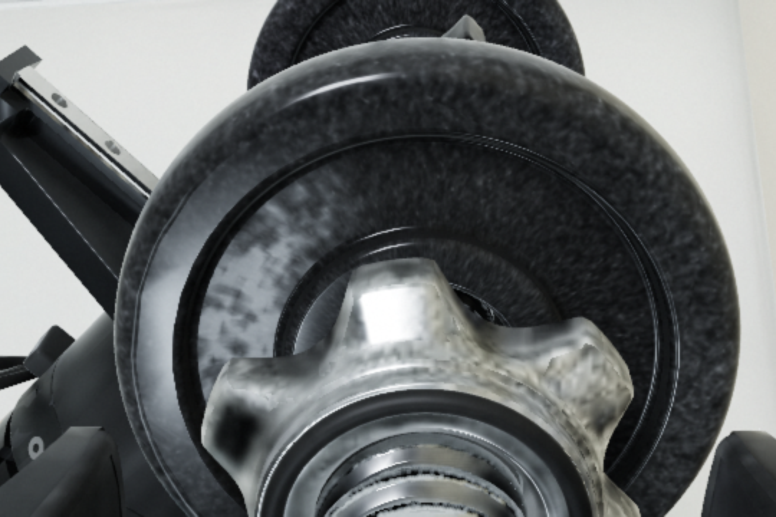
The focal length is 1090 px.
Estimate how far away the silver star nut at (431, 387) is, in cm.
12.5
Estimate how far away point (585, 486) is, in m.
0.12
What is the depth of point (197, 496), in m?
0.17
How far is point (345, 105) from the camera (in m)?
0.14
